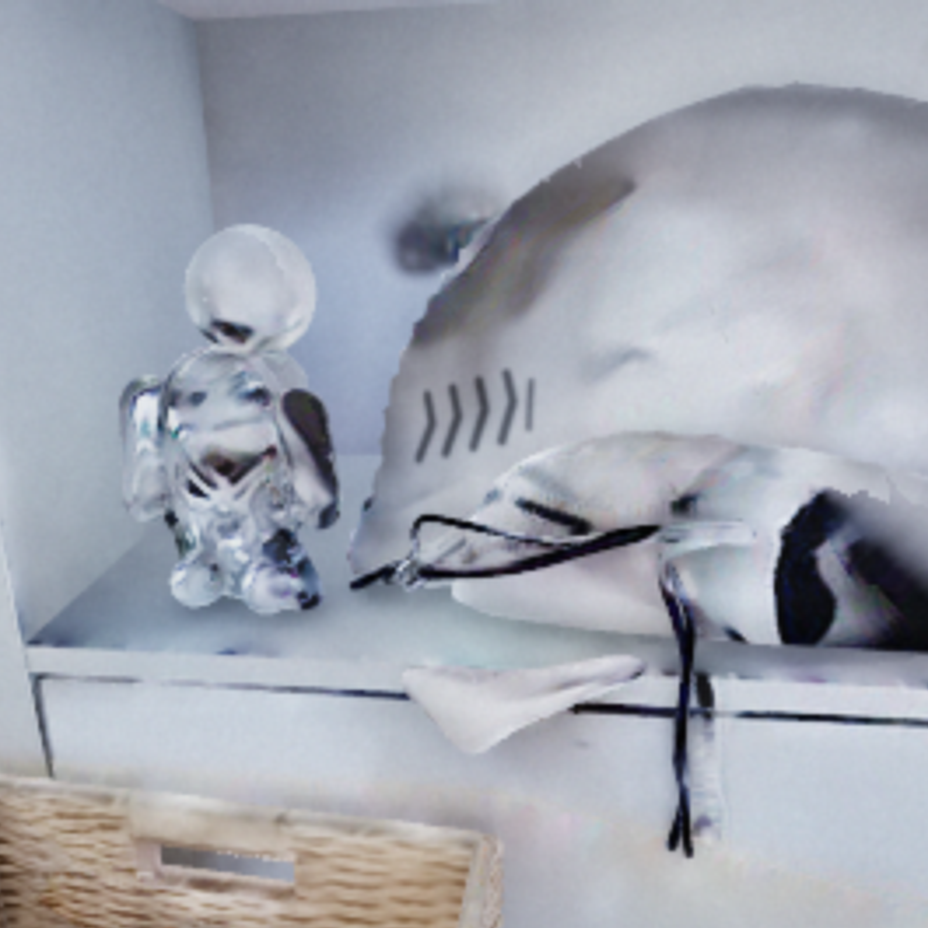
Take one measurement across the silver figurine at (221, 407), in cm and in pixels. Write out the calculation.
True size ≈ 18.7 cm
Endpoints: (203, 242), (243, 598)
Size in the image = √((243 − 203)² + (598 − 242)²) = 358 px
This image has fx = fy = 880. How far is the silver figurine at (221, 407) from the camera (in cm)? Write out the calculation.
Distance = focal length × true size ÷ size in the image = 880 × 18.7 ÷ 358 = 46.0 cm
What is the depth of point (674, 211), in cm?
51.7
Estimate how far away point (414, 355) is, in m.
0.526
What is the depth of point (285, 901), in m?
0.452
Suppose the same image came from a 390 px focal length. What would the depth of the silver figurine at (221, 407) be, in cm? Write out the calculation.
Distance = focal length × true size ÷ size in the image = 390 × 18.7 ÷ 358 = 20.4 cm
